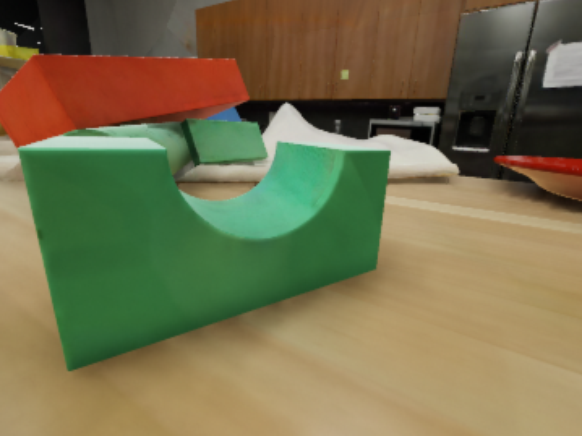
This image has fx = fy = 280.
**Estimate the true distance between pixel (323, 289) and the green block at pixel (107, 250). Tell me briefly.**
49 mm

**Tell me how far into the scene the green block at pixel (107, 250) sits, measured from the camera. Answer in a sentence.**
The camera is 48 mm from the green block at pixel (107, 250).

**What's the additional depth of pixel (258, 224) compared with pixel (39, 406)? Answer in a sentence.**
I'd say 25 mm.

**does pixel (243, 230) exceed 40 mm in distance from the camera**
yep

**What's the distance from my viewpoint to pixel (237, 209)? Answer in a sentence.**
It's 82 mm away.

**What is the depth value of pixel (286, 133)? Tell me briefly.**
Depth: 416 mm.

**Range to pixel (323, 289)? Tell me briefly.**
Approximately 74 mm.

